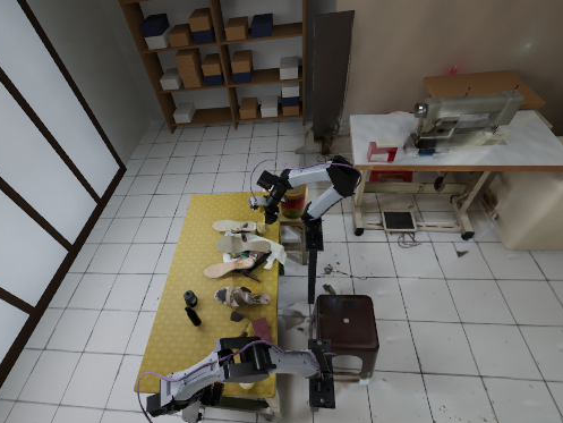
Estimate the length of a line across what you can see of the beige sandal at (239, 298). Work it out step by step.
True size: about 23.0 cm
Endpoints: (215, 298), (270, 298)
Size in pixels = 270 - 215 = 55 px
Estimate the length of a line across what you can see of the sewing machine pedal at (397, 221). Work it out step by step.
True size: about 23.3 cm
Endpoints: (383, 221), (415, 221)
Size in pixels = 415 - 383 = 32 px
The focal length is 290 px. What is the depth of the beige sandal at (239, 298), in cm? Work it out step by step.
Depth = focal length * true size / size in pixels = 290 * 23.0 / 55 = 121.3 cm
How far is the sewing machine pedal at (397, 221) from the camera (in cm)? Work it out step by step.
Depth = focal length * true size / size in pixels = 290 * 23.3 / 32 = 211.2 cm
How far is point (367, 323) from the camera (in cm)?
134.9
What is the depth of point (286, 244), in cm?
216.2
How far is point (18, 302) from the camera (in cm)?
194.3
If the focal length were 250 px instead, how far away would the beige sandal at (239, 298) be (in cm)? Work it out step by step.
Depth = focal length * true size / size in pixels = 250 * 23.0 / 55 = 104.5 cm
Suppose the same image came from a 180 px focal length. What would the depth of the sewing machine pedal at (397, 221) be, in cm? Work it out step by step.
Depth = focal length * true size / size in pixels = 180 * 23.3 / 32 = 131.1 cm
